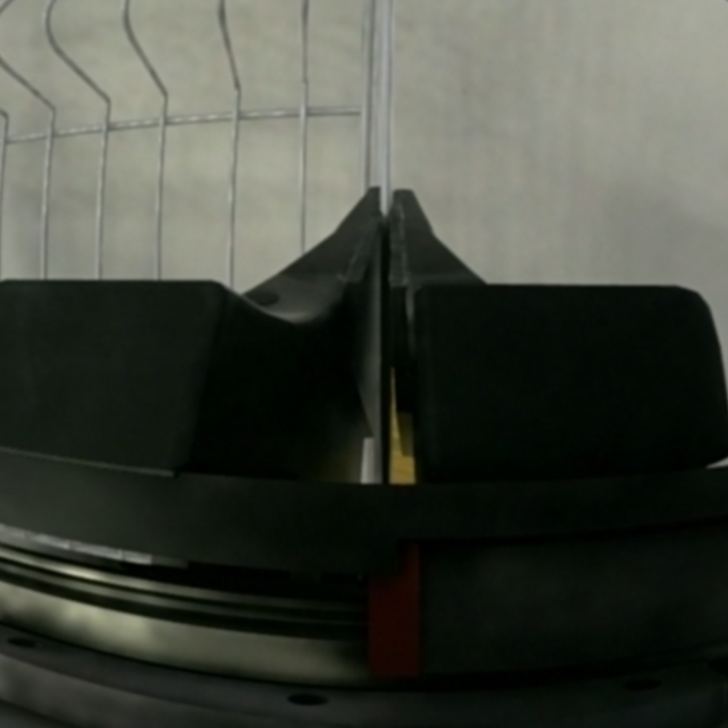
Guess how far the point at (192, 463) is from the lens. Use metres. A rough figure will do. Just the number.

0.03

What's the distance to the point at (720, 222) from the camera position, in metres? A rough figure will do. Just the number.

0.29

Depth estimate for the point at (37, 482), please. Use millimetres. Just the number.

32

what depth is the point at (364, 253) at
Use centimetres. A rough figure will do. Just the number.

10

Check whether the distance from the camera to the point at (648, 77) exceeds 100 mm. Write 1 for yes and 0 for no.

1

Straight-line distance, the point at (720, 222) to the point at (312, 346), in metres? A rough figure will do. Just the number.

0.33

